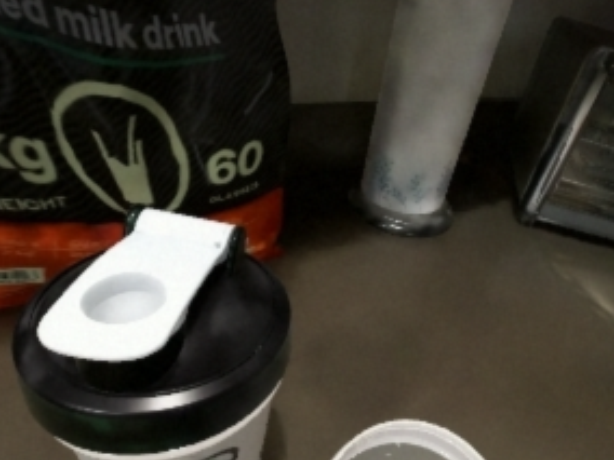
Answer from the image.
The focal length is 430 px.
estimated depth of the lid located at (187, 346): 0.160 m
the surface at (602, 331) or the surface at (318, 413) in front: the surface at (318, 413)
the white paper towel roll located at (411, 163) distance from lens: 0.536 m
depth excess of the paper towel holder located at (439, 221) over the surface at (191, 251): 0.418 m
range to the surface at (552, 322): 0.462 m
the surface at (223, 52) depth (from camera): 0.392 m
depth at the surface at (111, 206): 0.405 m
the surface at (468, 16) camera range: 0.431 m
